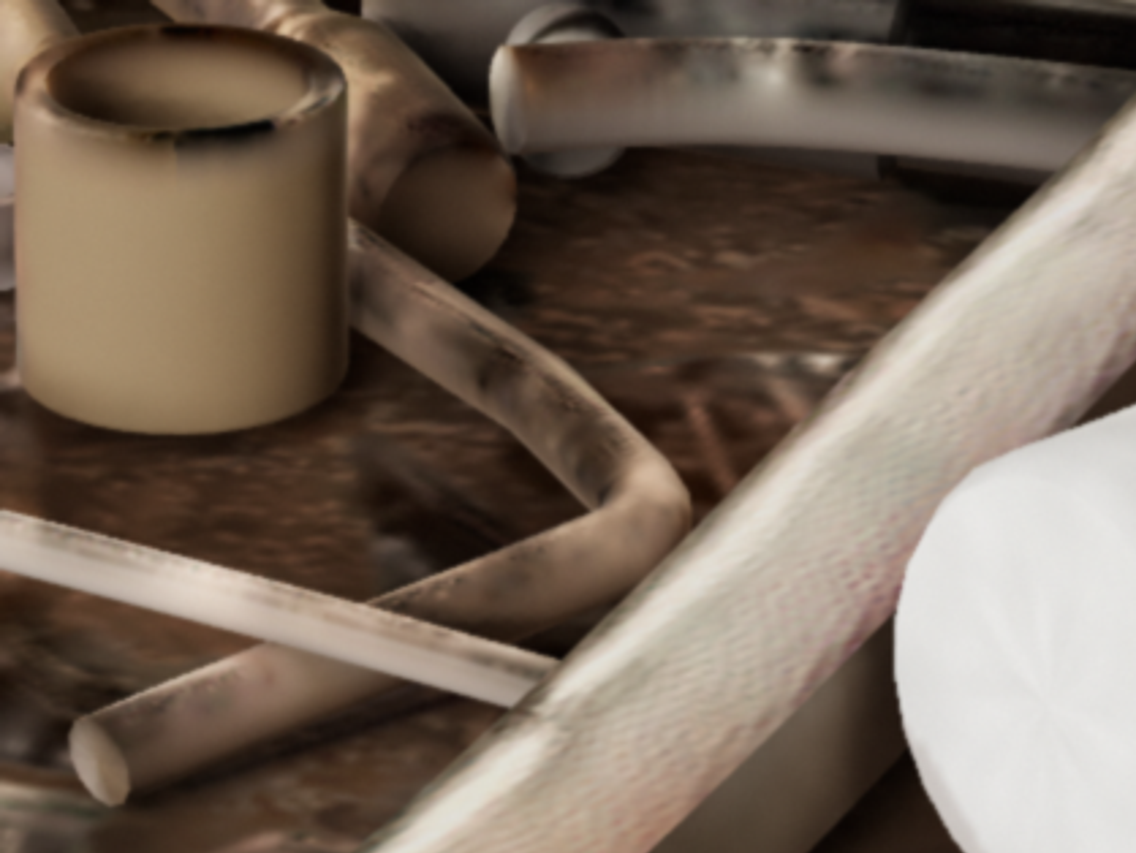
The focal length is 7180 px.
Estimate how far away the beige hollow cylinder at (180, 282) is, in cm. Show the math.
Physical size ~ 5.1 cm
Opposite edges: (180, 22), (180, 434)
Size in pixels = 434 - 22 = 412 px
Distance from the camera = focal length * physical size / size in pixels = 7180 * 5.1 / 412 = 88.9 cm
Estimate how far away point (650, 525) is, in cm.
80.5
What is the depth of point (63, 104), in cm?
84.8
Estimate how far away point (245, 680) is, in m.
0.774
